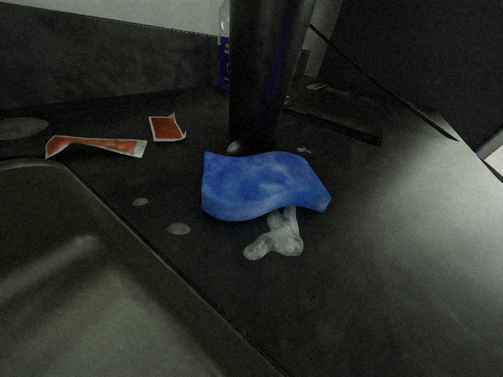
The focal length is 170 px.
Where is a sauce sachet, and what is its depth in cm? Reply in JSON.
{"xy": [160, 125], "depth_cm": 23.0}
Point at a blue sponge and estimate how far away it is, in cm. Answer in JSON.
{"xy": [279, 182], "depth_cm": 15.4}
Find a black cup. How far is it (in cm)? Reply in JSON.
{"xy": [255, 27], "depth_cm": 15.5}
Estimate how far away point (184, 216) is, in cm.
13.6
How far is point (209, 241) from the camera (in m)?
0.124
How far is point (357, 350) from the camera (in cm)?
9.0
